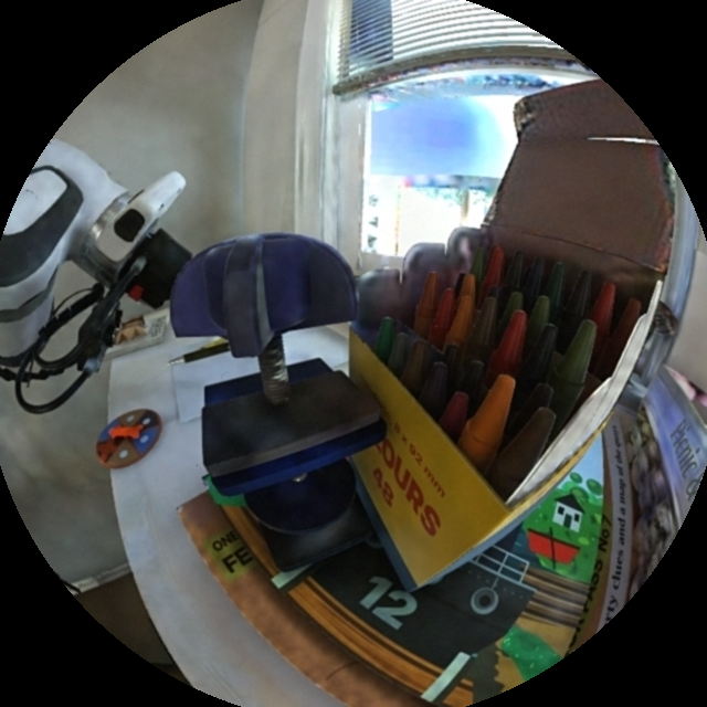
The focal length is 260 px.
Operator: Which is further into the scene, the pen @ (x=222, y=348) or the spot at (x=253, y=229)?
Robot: spot at (x=253, y=229)
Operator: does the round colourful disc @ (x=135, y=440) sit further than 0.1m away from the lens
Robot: Yes
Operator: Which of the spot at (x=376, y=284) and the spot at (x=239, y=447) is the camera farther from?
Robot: spot at (x=376, y=284)
